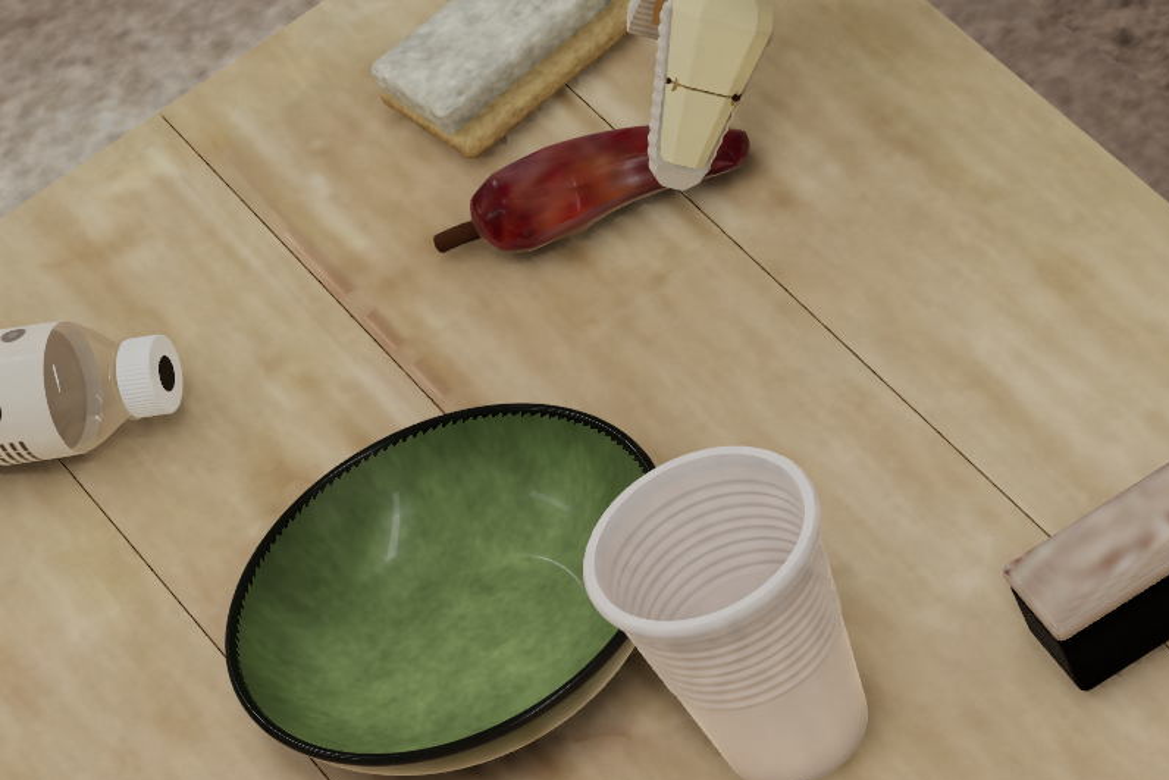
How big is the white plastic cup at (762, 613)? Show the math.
True size: about 14.3 cm
Edge pixels: (644, 475), (864, 732)
Size in pixels = sqrt((864 - 644)^2 + (732 - 475)^2) = 338 px
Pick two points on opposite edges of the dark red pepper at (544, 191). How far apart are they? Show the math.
True size: about 4.2 cm
Edge pixels: (530, 154), (562, 237)
Size in pixels = sqrt((562 - 530)^2 + (237 - 154)^2) = 89 px
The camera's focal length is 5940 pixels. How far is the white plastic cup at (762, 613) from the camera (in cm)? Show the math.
Distance = focal length * true size / size in pixels = 5940 * 14.3 / 338 = 251.3 cm
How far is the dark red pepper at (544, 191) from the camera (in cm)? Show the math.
Distance = focal length * true size / size in pixels = 5940 * 4.2 / 89 = 280.3 cm
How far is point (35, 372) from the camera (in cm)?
274.4
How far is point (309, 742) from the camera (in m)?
2.539
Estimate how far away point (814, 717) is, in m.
2.453
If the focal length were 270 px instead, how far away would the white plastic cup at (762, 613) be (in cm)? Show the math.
Distance = focal length * true size / size in pixels = 270 * 14.3 / 338 = 11.4 cm
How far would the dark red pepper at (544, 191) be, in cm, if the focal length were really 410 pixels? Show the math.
Distance = focal length * true size / size in pixels = 410 * 4.2 / 89 = 19.3 cm
